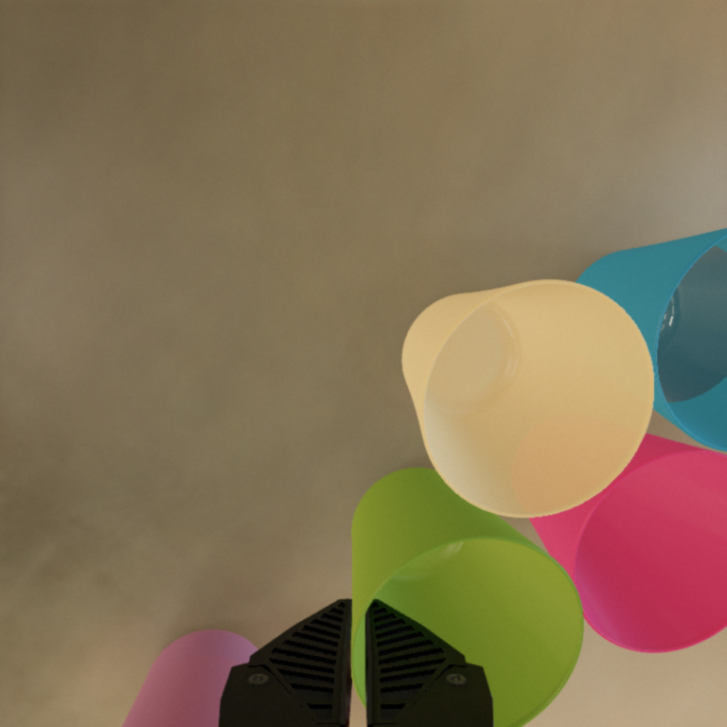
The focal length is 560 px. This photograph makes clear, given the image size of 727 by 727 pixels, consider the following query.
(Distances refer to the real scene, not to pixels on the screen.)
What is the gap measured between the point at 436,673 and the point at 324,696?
29 millimetres

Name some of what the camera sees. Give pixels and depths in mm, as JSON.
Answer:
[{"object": "cream cup", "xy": [559, 381], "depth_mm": 229}]

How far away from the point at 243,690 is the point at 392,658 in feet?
0.127

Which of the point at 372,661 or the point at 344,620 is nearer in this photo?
the point at 372,661

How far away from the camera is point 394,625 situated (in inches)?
6.61

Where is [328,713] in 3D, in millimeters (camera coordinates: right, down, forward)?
(-8, 78, 125)

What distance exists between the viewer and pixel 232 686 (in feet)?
0.440

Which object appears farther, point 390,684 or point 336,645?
point 336,645

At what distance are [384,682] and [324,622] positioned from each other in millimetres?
34

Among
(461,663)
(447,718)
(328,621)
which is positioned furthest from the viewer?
(328,621)

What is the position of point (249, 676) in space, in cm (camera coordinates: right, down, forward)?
(-2.8, 7.7, 13.9)

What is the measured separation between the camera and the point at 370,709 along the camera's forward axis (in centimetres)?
12.5

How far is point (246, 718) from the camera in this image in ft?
0.399

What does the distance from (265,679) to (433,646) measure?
0.046m

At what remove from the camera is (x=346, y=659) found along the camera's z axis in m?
0.146

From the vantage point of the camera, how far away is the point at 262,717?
122 mm

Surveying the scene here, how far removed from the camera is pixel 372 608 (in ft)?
0.590

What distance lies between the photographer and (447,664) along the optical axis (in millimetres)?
143
